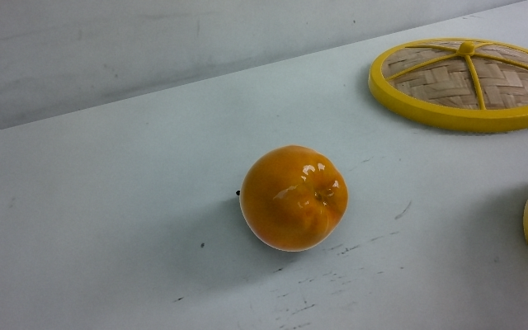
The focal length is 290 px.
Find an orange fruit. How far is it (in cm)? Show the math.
Pixel: (275, 196)
Edges: (255, 235), (329, 160)
Span in pixels = √((329 - 255)² + (235 - 160)²) = 105 px
Actual span ≈ 7.5 cm
Distance = focal length × actual span / span in pixels = 290 × 7.5 / 105 = 20.7 cm
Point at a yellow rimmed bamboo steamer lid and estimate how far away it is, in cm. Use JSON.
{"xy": [422, 90], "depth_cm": 34.1}
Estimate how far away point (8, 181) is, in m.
0.350
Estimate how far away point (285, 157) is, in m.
0.203
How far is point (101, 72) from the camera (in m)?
0.443
